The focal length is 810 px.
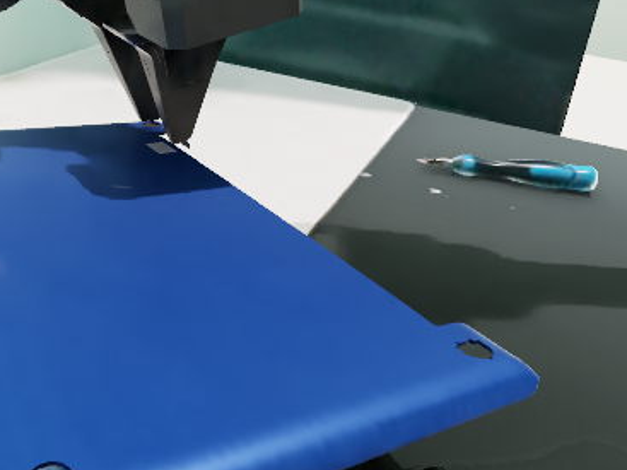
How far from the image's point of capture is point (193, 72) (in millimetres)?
381

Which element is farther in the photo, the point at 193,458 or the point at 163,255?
the point at 163,255

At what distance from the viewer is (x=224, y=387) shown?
21.0 cm

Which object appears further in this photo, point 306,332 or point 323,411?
point 306,332

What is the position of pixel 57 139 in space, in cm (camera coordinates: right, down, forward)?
(-11.8, -4.4, 36.9)

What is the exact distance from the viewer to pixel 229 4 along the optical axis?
0.302m

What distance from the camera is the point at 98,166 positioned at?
0.345 metres

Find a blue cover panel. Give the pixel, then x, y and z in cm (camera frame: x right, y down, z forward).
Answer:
(197, 383), at (-3.0, 3.9, 21.0)

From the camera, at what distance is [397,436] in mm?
213

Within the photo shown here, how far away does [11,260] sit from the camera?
25.7cm

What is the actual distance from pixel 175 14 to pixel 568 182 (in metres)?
0.346

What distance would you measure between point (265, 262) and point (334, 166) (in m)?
0.265

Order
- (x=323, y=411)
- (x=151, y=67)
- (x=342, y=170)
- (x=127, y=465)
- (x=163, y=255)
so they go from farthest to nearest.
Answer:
(x=342, y=170), (x=151, y=67), (x=163, y=255), (x=323, y=411), (x=127, y=465)

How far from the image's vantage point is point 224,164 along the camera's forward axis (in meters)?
0.516

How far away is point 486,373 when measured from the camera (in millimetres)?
238

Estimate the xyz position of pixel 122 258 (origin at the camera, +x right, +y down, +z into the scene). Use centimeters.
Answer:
(-6.4, 0.8, 26.9)

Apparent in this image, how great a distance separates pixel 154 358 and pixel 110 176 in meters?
0.138

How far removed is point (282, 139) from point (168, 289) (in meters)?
0.334
